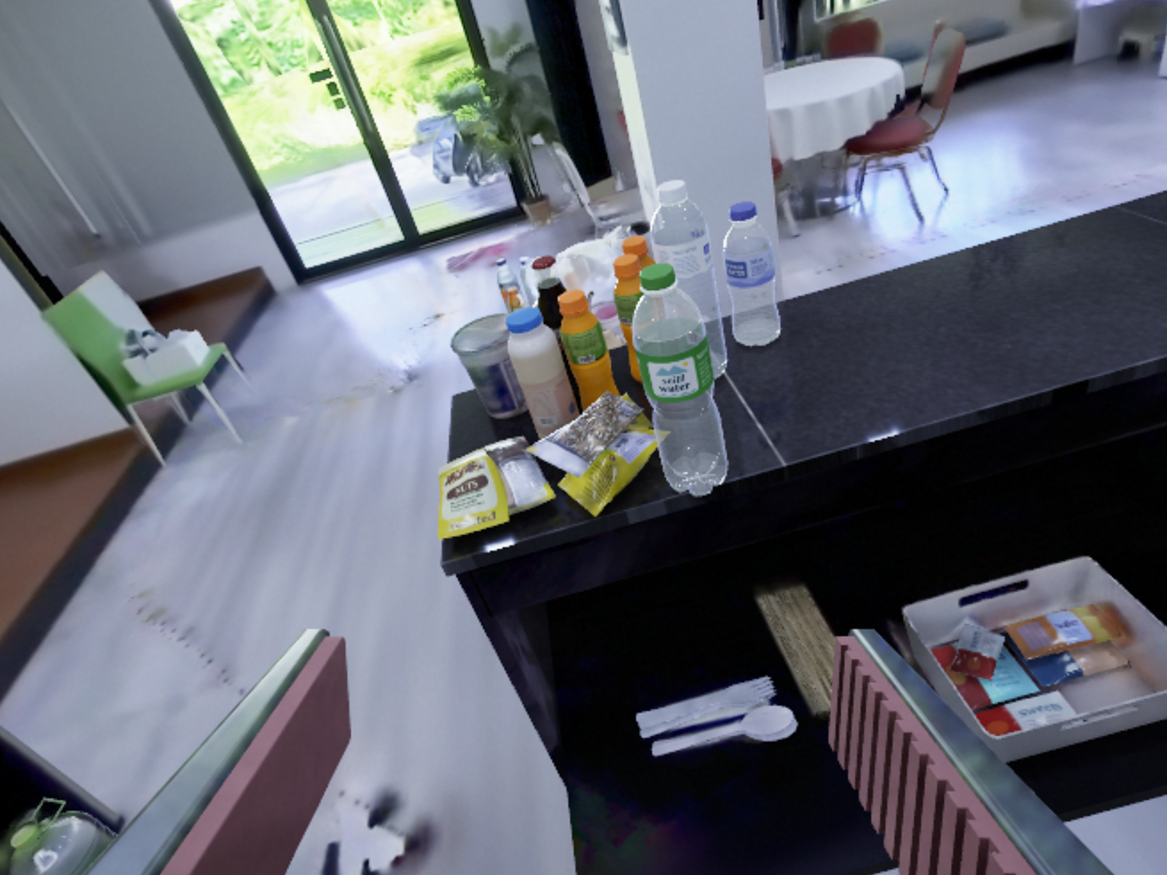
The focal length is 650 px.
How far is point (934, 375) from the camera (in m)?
0.703
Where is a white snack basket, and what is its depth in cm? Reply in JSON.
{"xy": [1077, 581], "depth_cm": 83.9}
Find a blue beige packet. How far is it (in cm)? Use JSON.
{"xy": [1105, 656], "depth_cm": 78.5}
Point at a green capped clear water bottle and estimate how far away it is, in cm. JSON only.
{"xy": [674, 323], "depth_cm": 53.3}
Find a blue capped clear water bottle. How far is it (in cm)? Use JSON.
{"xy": [750, 310], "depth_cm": 80.5}
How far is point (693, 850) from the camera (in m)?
0.739
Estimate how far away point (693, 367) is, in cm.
55.4
